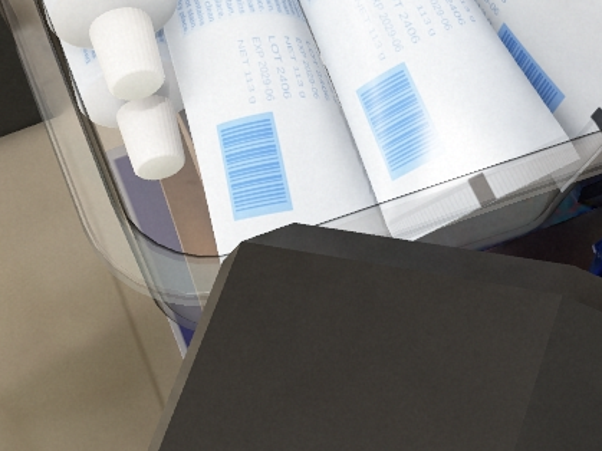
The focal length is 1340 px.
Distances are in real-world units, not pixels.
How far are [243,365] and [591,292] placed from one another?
42 millimetres

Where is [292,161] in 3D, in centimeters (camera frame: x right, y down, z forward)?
(-0.2, -1.8, 37.5)

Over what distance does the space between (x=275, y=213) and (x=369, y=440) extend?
0.227m

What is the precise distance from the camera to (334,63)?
0.383m

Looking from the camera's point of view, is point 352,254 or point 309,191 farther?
point 309,191

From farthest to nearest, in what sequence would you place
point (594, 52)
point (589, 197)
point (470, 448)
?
point (589, 197), point (594, 52), point (470, 448)

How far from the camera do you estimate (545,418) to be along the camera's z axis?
13.7cm

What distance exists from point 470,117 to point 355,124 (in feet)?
0.107

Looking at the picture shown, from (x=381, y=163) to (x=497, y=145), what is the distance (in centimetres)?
3.3

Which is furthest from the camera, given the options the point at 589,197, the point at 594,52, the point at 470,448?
the point at 589,197

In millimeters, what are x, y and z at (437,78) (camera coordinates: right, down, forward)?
(38, -41, 373)

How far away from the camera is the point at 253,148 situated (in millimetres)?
372

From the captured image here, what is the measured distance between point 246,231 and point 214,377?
0.207 m

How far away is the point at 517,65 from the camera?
14.93 inches

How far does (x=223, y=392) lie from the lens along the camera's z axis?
15.7cm

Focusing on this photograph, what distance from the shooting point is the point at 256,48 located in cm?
37.9

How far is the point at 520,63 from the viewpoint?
1.254 ft

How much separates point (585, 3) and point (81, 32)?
0.138 meters

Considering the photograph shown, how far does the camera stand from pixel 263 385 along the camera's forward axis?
0.155m

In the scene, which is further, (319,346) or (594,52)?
(594,52)

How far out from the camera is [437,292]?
148mm

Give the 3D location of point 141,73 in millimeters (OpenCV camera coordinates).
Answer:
(-42, -40, 359)

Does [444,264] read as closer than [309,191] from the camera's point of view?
Yes
